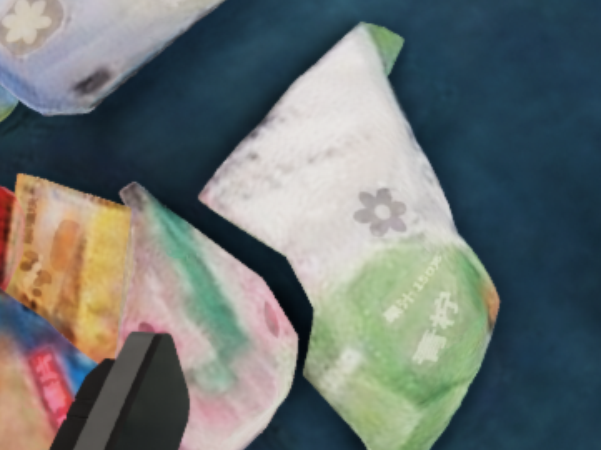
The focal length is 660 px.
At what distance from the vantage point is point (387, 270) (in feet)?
0.78

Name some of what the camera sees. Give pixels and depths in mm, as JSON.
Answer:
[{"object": "white green snack bag", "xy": [378, 215], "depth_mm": 243}]

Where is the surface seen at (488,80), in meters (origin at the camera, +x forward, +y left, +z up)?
(0.291, -0.087, 0.067)

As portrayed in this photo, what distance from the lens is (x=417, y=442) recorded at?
256mm

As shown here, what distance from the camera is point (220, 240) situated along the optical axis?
0.999ft

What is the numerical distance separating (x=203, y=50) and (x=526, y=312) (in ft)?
0.65

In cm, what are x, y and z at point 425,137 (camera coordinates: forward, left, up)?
(29.3, -5.7, 4.0)

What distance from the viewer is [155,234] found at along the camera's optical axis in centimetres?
28.4

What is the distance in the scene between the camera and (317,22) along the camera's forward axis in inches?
12.18

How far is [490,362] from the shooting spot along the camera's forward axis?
0.28 meters

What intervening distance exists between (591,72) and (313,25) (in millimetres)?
137

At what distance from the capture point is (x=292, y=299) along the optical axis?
295mm

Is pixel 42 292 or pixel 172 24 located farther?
pixel 42 292

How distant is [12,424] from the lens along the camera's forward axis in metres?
0.24

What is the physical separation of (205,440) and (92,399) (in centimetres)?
15.6

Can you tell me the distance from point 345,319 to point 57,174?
0.17 meters
